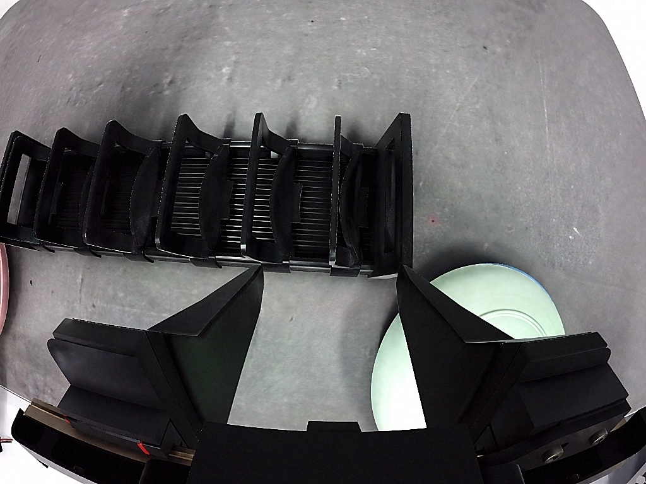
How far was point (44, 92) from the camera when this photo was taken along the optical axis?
29.9 cm

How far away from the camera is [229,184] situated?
0.883ft

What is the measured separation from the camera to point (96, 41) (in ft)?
1.03

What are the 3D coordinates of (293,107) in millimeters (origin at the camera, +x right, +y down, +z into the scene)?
(-29, -135, 298)

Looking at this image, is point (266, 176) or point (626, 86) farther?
point (626, 86)

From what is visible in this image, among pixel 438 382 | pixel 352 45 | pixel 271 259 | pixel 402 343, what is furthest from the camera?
pixel 352 45

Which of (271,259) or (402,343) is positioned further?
(271,259)

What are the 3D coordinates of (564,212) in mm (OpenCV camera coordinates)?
(278, -34, 292)

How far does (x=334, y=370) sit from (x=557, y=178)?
1.069 feet

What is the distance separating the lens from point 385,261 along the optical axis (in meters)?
0.23

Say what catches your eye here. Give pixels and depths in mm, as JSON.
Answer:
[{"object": "black dish rack", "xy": [351, 210], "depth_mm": 261}]

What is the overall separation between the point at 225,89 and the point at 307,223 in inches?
6.79

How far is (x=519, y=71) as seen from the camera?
32.0 centimetres

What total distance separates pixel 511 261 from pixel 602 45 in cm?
51.5

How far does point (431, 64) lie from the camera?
314 mm

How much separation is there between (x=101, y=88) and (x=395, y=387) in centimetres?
45.4

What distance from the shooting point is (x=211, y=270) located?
0.890 ft

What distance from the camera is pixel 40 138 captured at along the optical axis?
28.8cm
